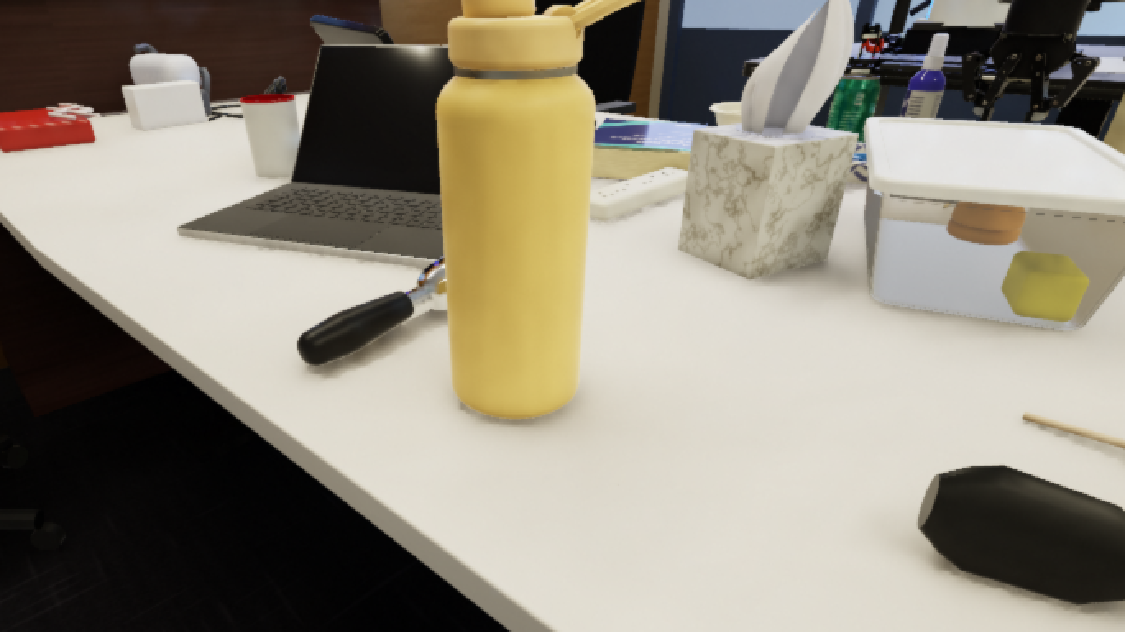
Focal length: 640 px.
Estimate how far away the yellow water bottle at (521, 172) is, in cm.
36.1
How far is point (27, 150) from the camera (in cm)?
121.6
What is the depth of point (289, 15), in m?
1.835
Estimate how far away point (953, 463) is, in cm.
37.2
